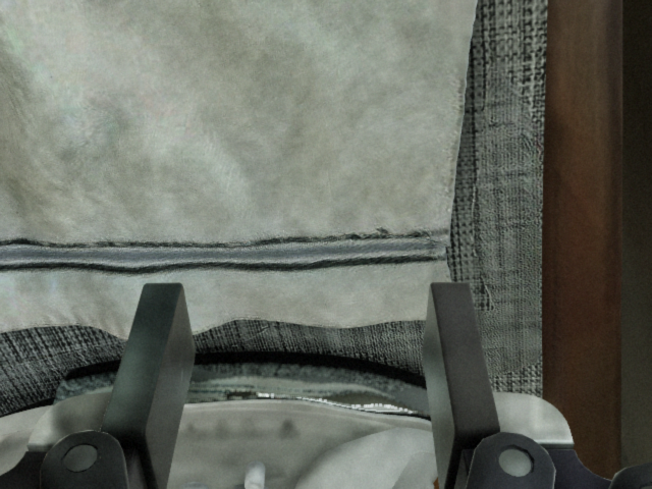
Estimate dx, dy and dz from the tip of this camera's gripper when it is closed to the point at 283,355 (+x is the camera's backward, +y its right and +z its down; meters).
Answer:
(-0.200, -0.016, 0.040)

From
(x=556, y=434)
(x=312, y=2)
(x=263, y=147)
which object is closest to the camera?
(x=556, y=434)

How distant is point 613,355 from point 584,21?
0.176 metres

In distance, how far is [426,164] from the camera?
276mm

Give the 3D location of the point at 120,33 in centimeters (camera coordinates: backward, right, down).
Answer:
(-25.0, -7.0, -7.2)

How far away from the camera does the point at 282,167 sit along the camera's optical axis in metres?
0.288

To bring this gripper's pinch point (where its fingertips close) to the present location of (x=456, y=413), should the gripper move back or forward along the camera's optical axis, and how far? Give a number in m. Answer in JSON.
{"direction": "back", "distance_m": 0.036}

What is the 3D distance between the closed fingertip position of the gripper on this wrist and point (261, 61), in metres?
0.134

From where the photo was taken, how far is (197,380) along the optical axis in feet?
1.114

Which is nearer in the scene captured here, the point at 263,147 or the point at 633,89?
the point at 263,147

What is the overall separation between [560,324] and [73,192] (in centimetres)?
22.4

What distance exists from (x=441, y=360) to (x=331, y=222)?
17.6 cm

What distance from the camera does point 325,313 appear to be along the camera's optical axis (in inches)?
13.04

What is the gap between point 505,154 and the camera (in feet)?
0.927

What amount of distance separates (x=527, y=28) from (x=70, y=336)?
0.246 meters

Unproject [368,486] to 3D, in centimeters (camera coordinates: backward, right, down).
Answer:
(-32.2, 1.9, 10.7)

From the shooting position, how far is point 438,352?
130 mm

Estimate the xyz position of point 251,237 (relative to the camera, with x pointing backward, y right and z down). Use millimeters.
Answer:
(-302, -31, -3)

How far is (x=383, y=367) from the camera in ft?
1.165

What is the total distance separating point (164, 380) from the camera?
12.6 centimetres

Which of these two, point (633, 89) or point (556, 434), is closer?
point (556, 434)

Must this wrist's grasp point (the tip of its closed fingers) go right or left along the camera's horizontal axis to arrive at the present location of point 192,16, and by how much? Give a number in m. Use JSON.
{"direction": "left", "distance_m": 0.042}

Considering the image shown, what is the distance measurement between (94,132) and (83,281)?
0.079 meters

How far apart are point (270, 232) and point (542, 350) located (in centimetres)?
14.9

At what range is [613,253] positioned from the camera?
12.56 inches

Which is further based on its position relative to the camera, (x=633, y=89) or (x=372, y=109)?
(x=633, y=89)

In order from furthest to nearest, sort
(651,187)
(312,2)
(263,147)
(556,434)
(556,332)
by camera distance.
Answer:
(651,187) → (556,332) → (263,147) → (312,2) → (556,434)
